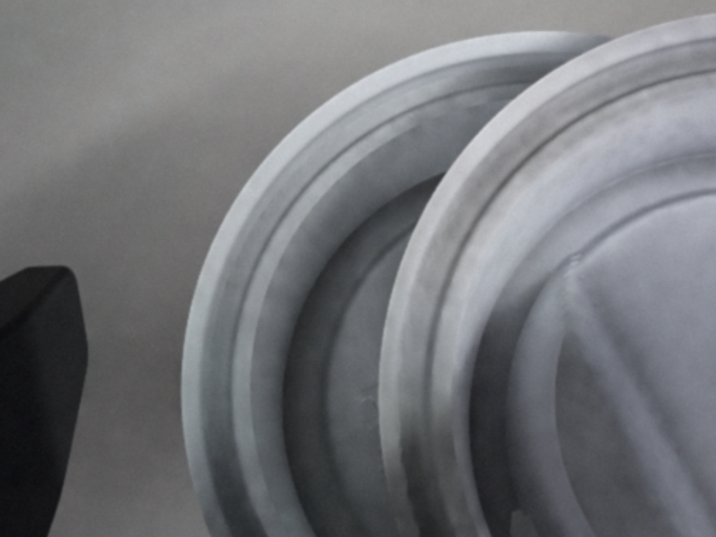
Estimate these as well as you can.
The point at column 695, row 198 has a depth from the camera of 0.15 meters.
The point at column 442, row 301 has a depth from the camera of 0.13 meters.
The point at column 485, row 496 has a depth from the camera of 0.14 meters.
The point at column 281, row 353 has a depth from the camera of 0.16 meters.
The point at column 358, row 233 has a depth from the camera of 0.17 meters.
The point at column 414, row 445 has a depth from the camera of 0.13 meters.
